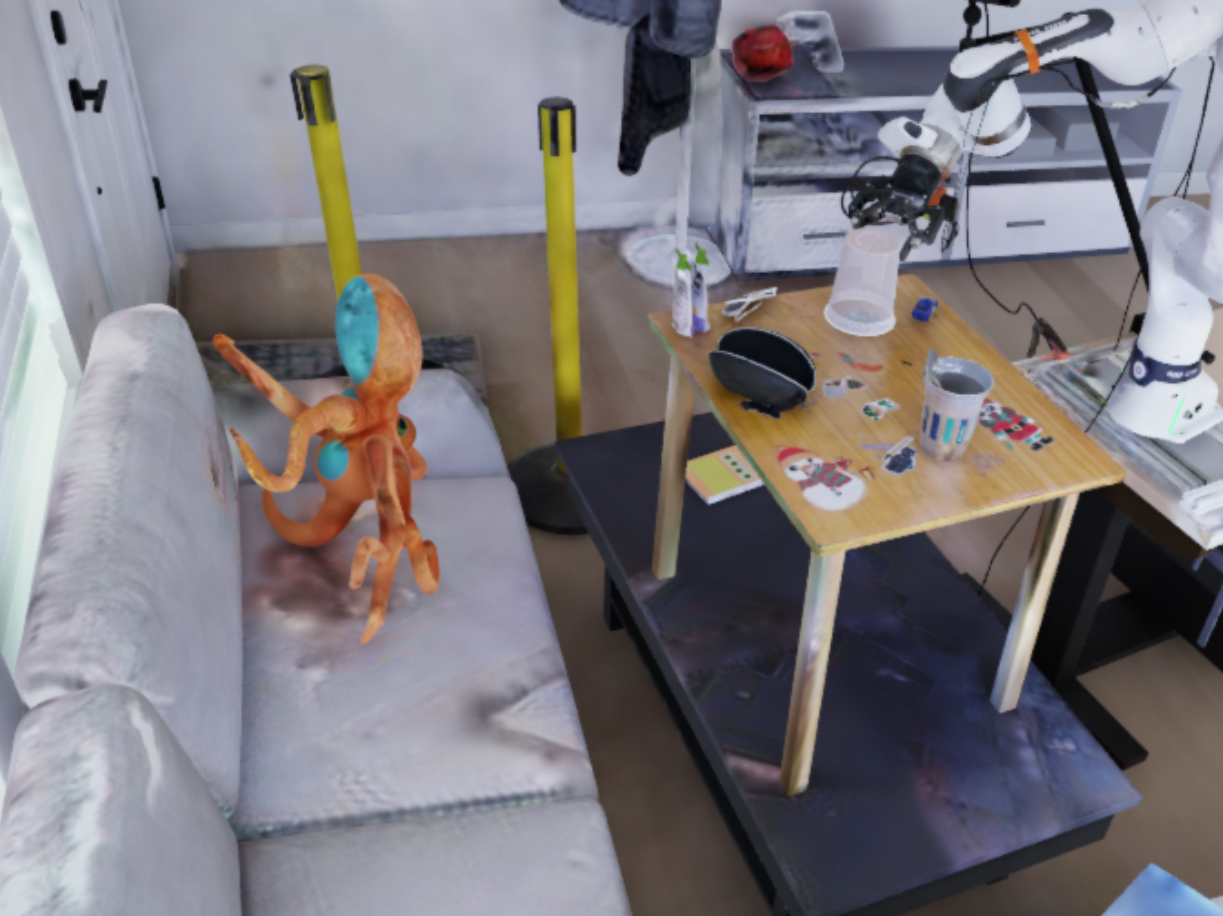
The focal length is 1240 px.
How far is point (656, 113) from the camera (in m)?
3.70
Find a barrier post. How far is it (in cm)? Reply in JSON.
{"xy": [566, 293], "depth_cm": 276.4}
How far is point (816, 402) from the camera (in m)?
1.84
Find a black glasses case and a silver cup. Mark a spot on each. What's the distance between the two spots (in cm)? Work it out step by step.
Black glasses case: at (775, 371), depth ≈ 178.7 cm
Silver cup: at (938, 440), depth ≈ 173.1 cm
Difference across the image ≈ 25.0 cm
Depth difference = 178.7 - 173.1 = 5.6 cm
Distance = √(difference across the image² + depth difference²) = √(25.0² + 5.6²) = 25.6 cm
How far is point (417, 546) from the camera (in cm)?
215.2
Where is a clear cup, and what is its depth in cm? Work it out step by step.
Pixel: (876, 258)
Edge pixels: (858, 335), (866, 227)
Apparent size = √((866 - 858)² + (335 - 227)²) = 108 px
Real size ≈ 16.9 cm
Distance = focal length · real size / apparent size = 1240 · 16.9 / 108 = 194.0 cm
